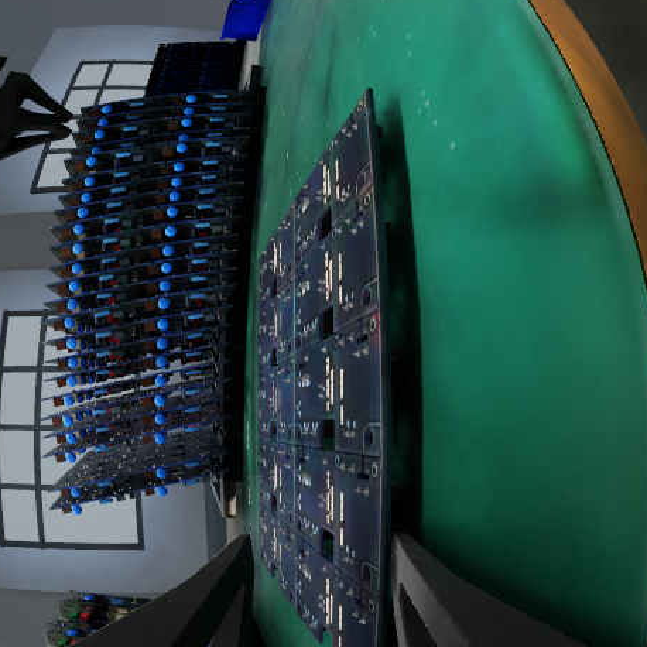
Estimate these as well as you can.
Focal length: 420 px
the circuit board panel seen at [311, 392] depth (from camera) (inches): 6.4
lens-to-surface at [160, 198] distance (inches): 13.5
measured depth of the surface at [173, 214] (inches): 13.2
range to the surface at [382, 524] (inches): 3.9
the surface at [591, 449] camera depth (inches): 2.3
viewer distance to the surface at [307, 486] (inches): 6.2
